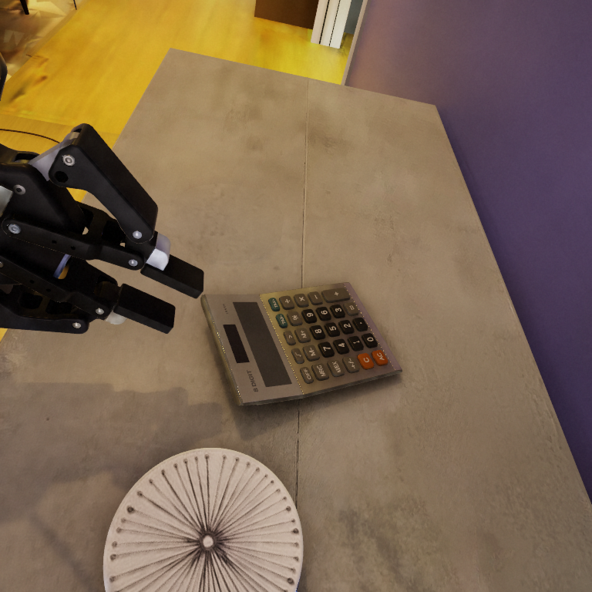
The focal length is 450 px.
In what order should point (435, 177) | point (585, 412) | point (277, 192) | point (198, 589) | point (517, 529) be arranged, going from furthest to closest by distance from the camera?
point (435, 177) → point (277, 192) → point (585, 412) → point (517, 529) → point (198, 589)

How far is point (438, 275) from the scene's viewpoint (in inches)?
18.56

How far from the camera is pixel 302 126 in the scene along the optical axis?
0.626m

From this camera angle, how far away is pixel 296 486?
299 mm

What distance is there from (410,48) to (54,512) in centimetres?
101.0

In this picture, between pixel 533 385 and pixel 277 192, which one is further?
pixel 277 192

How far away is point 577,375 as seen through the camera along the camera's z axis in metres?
0.392

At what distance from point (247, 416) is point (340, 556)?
108 millimetres

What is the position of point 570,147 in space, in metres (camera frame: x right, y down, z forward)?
(0.266, -0.144, 0.436)

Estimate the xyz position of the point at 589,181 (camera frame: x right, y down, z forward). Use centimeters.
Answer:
(26.5, -10.3, 40.7)

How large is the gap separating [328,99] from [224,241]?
37.9cm

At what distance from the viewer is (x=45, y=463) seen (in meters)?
0.278

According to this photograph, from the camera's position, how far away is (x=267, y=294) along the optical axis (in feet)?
1.270

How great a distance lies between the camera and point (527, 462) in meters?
0.345

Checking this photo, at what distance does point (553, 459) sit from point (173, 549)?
0.289 m

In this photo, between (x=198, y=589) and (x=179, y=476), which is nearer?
(x=198, y=589)

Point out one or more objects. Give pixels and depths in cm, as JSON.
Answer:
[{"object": "gray calculator", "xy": [317, 331], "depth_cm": 37.0}]

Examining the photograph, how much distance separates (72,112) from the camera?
74.21 inches
